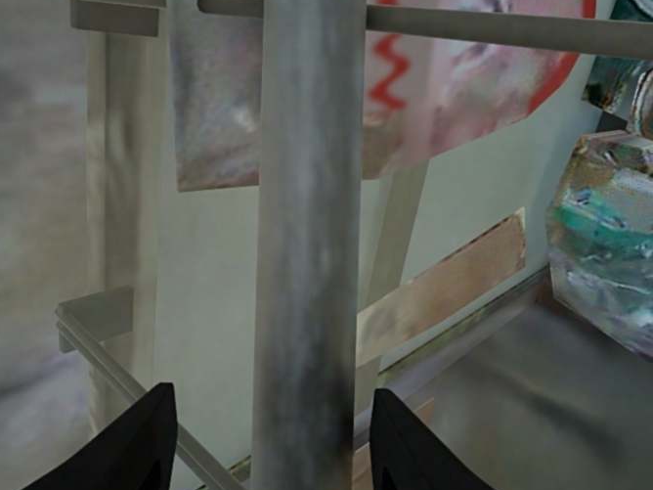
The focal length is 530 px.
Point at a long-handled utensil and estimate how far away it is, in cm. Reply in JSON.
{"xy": [295, 83], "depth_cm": 9.0}
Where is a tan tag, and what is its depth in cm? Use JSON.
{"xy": [389, 326], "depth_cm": 21.4}
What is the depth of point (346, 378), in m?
0.10
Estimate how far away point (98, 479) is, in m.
0.07
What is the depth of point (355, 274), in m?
0.10
